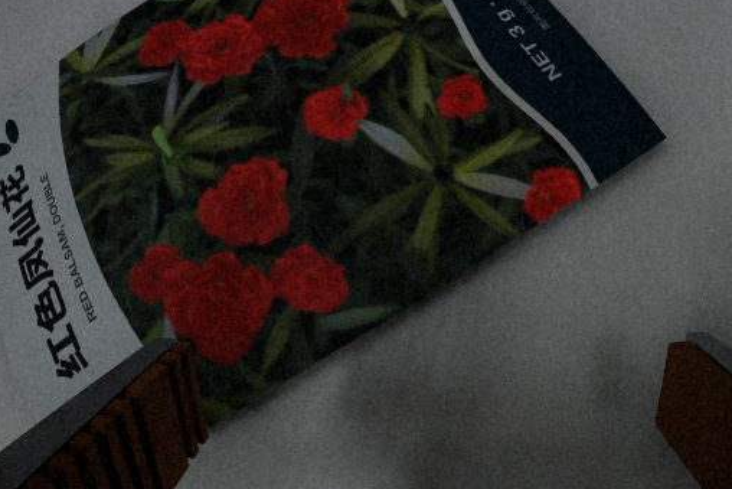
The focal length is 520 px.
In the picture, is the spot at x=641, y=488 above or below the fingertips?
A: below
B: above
A
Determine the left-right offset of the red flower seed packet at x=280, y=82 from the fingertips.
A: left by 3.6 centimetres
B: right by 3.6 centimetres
A
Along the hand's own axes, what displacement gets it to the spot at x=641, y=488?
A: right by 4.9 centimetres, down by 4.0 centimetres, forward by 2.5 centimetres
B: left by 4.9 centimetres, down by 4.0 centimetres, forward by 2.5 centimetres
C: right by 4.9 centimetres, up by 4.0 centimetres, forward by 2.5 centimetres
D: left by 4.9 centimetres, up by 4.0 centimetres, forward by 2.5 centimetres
A
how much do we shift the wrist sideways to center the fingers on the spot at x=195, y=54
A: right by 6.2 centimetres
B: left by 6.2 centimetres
B
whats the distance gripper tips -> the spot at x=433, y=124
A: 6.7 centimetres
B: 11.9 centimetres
A
